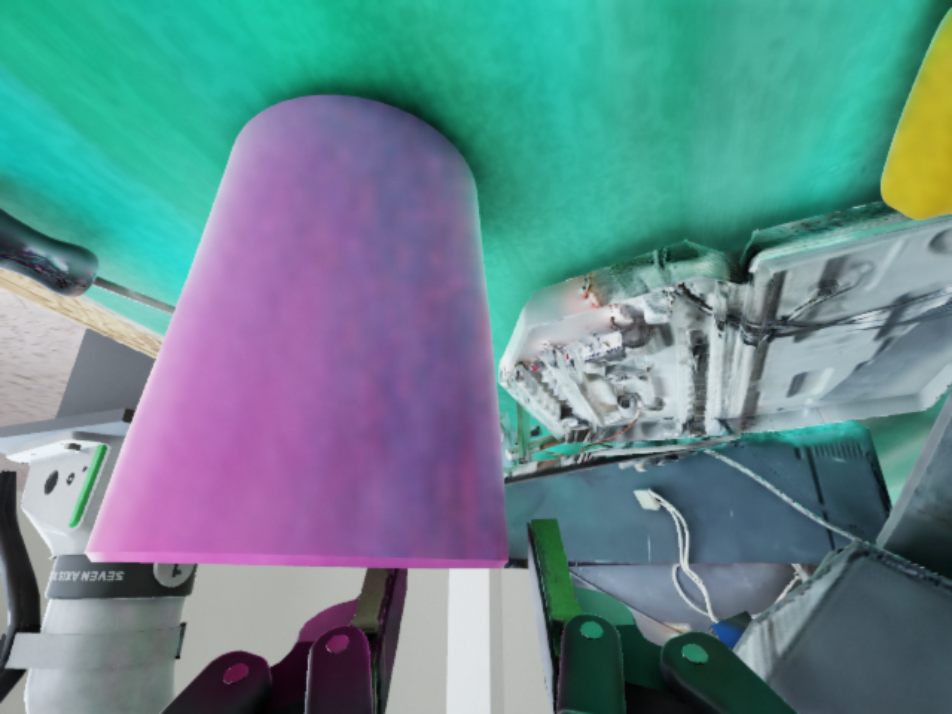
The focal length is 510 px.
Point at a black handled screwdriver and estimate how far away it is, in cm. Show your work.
Pixel: (31, 250)
Endpoints: (70, 297), (91, 251)
Size in pixels = √((91 − 70)² + (297 − 251)²) = 51 px
Actual size ≈ 2.2 cm
Distance from the camera = focal length × actual size / size in pixels = 510 × 2.2 / 51 = 22.0 cm
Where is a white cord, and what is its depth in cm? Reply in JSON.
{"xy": [650, 503], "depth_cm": 52.9}
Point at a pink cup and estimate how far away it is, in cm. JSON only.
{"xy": [335, 368], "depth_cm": 11.3}
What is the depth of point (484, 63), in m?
0.149
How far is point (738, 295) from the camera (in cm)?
23.2
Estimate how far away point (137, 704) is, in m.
0.436
